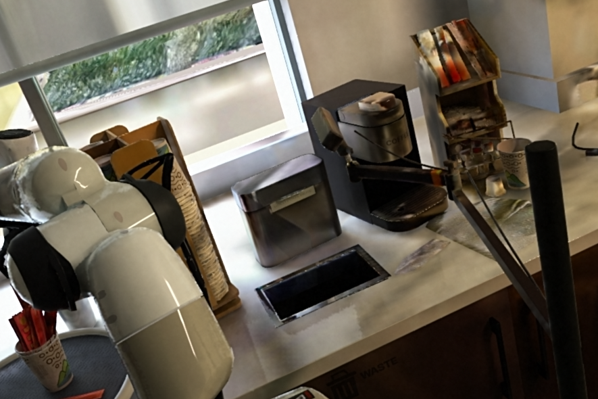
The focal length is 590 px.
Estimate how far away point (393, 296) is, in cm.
128.3
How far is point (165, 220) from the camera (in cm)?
73.7
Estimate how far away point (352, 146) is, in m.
1.507
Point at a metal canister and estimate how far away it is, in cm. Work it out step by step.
Position in the image: (273, 212)
Edges: (244, 226), (332, 195)
Apparent size = √((332 - 244)² + (226 - 195)²) = 93 px
True size ≈ 24.2 cm
Distance = focal length × true size / apparent size = 590 × 24.2 / 93 = 153.5 cm
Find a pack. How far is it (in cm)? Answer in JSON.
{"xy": [80, 397], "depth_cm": 121.1}
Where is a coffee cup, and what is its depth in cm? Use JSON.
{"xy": [47, 357], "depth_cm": 122.5}
